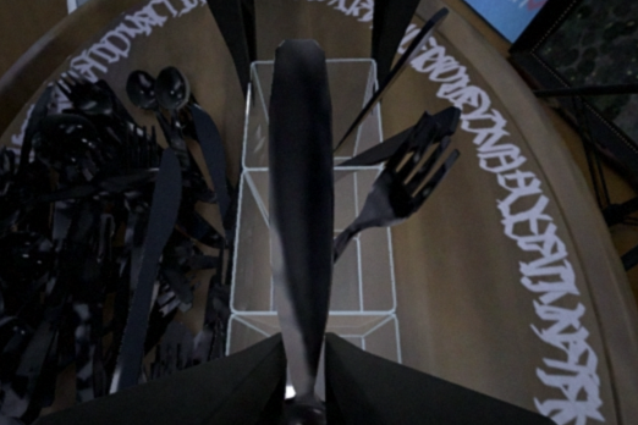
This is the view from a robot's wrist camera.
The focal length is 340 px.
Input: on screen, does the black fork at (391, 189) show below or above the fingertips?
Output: The black fork at (391, 189) appears above the fingertips in the image.
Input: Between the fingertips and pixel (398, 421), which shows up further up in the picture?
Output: In the picture, the fingertips appear further up.
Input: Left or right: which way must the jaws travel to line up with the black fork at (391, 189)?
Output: Confirmed: right.
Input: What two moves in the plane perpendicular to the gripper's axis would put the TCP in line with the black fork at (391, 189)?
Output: Move the gripper 39mm right and 46mm up.
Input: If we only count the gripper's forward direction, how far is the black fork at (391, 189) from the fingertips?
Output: It's 60mm.
